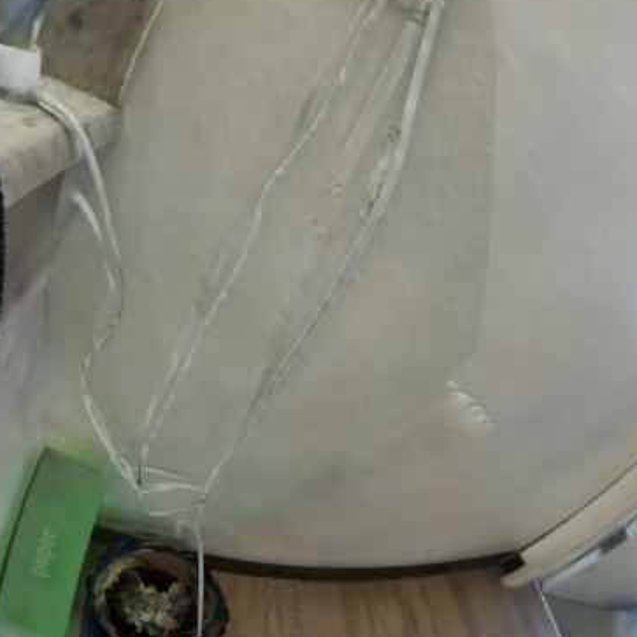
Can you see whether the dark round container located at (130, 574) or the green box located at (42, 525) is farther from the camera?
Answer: The dark round container.
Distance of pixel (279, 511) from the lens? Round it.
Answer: Approximately 58 cm.
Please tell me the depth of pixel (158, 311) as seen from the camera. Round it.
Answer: Approximately 33 cm.
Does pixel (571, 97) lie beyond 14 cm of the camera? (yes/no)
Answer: Yes.
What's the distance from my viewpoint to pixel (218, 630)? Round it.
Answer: Approximately 48 cm.
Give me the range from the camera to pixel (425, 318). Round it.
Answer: Approximately 36 cm.
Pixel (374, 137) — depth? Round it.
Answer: Approximately 25 cm.
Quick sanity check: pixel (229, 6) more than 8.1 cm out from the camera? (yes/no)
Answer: Yes.
